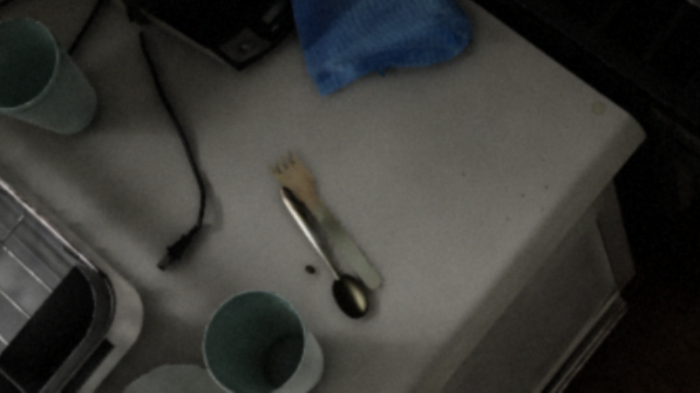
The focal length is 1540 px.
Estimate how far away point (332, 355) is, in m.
1.388
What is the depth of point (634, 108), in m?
1.491
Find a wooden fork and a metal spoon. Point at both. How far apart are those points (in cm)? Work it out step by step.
Wooden fork: at (289, 178), depth ≈ 145.0 cm
Metal spoon: at (352, 291), depth ≈ 140.1 cm
Offset across the image ≈ 11.4 cm
Depth offset = 145.0 − 140.1 = 4.9 cm
Total distance = √(offset across the image² + depth offset²) = √(11.4² + 4.9²) = 12.4 cm
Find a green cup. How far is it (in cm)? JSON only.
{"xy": [52, 111], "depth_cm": 142.8}
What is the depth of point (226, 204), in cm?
145.8
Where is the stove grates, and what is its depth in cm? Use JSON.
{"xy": [629, 65], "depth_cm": 138.1}
